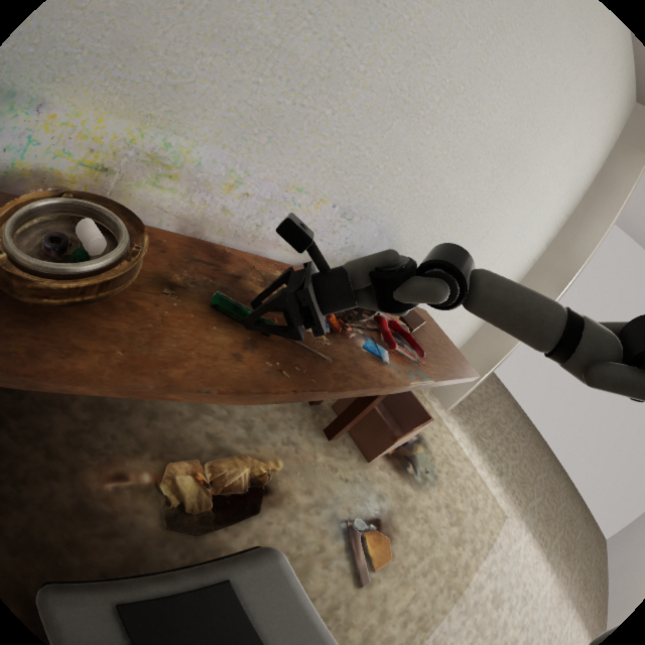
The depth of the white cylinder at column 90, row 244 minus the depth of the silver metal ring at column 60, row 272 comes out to 5.9 centimeters.
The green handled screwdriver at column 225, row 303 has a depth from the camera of 37.9 centimeters.
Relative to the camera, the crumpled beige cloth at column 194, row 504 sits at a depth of 54.0 centimeters.
